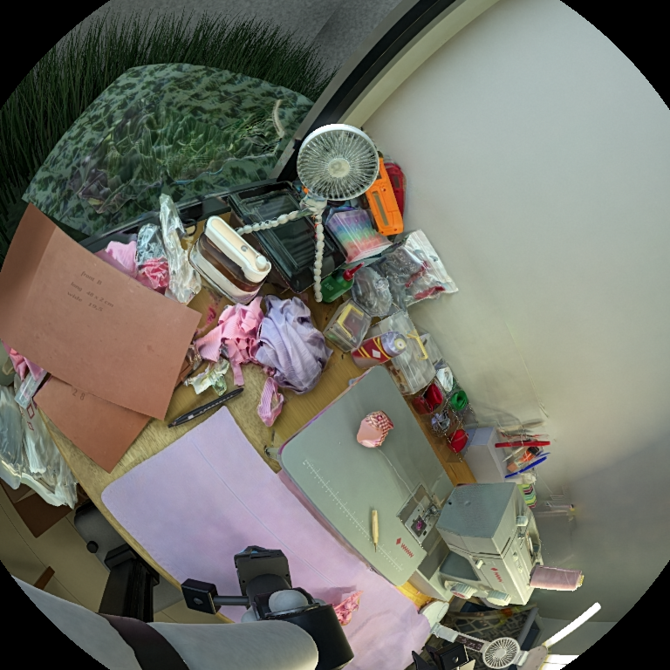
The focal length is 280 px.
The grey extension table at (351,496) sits 39 cm from the camera.
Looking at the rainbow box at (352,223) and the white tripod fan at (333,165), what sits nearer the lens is the white tripod fan.
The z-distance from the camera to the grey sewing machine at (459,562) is 42 cm.
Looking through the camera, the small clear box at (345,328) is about 53 cm away.
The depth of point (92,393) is 27 cm.
